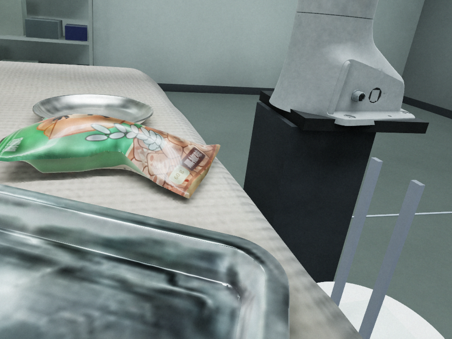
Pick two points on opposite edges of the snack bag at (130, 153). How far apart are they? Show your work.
True size: about 16.4 cm
Edge pixels: (11, 133), (209, 167)
Size in pixels = sqrt((209 - 11)^2 + (167 - 133)^2) = 201 px
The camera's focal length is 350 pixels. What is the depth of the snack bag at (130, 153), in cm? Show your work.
Depth = focal length * true size / size in pixels = 350 * 16.4 / 201 = 28.6 cm
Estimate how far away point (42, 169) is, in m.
0.283
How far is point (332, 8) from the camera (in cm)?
47.3
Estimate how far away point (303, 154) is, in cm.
52.1
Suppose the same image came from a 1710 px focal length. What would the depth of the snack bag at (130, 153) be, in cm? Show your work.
Depth = focal length * true size / size in pixels = 1710 * 16.4 / 201 = 139.5 cm
